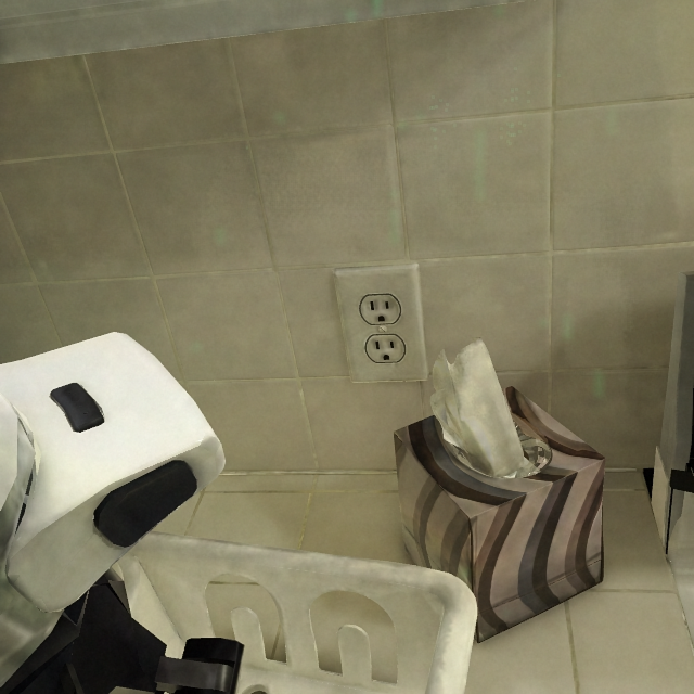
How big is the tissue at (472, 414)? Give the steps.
Real span: about 8.3 cm
Opposite edges: (454, 363), (495, 477)
Apparent span = sqrt((495 - 454)^2 + (477 - 363)^2) = 121 px
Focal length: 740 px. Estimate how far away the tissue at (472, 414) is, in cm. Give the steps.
Distance = focal length * real span / apparent span = 740 * 8.3 / 121 = 50.8 cm
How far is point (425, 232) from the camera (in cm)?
57.9
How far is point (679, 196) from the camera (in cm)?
53.7
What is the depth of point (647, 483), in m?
0.681
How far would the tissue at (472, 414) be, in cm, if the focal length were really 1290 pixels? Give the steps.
Distance = focal length * real span / apparent span = 1290 * 8.3 / 121 = 88.5 cm
